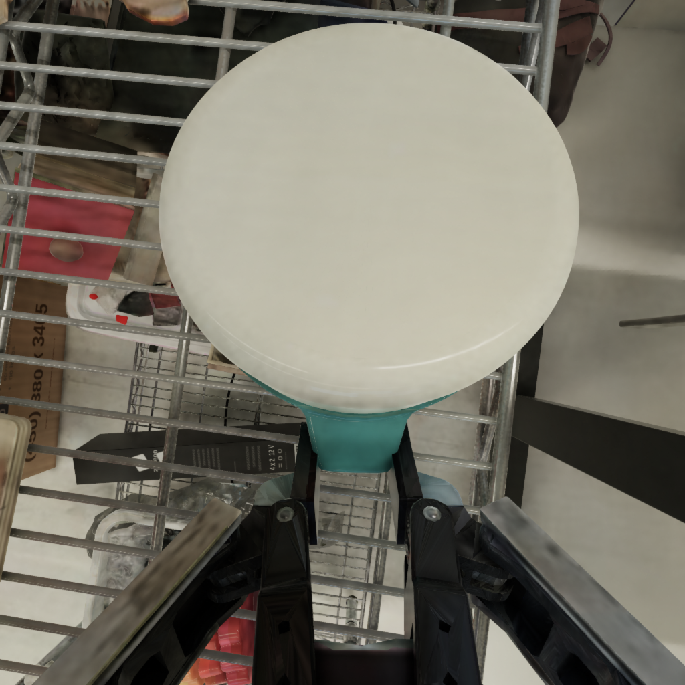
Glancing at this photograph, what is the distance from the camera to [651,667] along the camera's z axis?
7.0 cm

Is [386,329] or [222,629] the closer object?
[386,329]

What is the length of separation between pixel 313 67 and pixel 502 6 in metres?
0.924

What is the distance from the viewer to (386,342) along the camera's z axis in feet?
0.297

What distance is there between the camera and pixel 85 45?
0.495m

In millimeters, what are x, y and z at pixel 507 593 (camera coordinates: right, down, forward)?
(45, 69, 102)

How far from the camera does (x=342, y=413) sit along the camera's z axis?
128mm

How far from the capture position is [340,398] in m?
0.092

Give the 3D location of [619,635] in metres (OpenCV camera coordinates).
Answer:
(0.056, 0.059, 0.075)

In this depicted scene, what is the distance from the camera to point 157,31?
0.540 m

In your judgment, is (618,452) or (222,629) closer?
(618,452)

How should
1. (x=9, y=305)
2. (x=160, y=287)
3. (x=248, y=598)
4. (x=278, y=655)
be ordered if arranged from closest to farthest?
1. (x=278, y=655)
2. (x=160, y=287)
3. (x=9, y=305)
4. (x=248, y=598)

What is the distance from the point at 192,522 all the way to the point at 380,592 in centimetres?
10.7

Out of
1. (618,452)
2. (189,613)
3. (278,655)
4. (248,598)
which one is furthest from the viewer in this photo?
(248,598)

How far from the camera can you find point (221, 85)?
0.352ft

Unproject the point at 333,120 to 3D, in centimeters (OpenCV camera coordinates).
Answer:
(-0.3, -6.2, 10.4)

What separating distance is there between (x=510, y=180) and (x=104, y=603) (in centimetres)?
86.0

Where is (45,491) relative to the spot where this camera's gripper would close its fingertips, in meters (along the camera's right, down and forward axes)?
(-0.142, 0.029, 0.022)

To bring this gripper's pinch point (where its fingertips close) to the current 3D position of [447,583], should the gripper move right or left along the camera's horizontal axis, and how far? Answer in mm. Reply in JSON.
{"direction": "right", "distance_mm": 20}

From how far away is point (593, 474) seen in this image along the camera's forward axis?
0.486 meters

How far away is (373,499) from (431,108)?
0.489ft

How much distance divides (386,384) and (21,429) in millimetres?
175

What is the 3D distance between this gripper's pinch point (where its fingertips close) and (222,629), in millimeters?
529

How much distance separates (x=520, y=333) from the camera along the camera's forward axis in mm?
93

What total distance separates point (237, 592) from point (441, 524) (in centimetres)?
5.9

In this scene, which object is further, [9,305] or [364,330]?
[9,305]

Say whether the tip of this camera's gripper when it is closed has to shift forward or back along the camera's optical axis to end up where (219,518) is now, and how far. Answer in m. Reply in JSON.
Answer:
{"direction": "back", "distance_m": 0.051}
